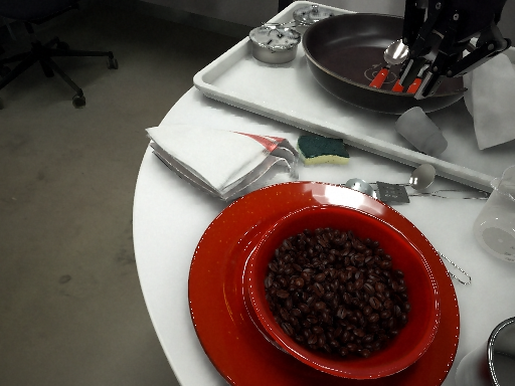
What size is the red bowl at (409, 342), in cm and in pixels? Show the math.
Real size ≈ 16.1 cm
Edge pixels: (255, 247), (434, 336)
Size in the image = √((434 - 255)² + (336 - 247)²) = 200 px
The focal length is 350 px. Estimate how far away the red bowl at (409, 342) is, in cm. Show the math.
Depth = focal length × real size / size in the image = 350 × 16.1 / 200 = 28.2 cm
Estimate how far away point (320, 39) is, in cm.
68.4
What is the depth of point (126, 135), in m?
1.668
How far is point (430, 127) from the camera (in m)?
0.478
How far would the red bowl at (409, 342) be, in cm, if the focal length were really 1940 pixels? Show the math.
Depth = focal length × real size / size in the image = 1940 × 16.1 / 200 = 156.2 cm
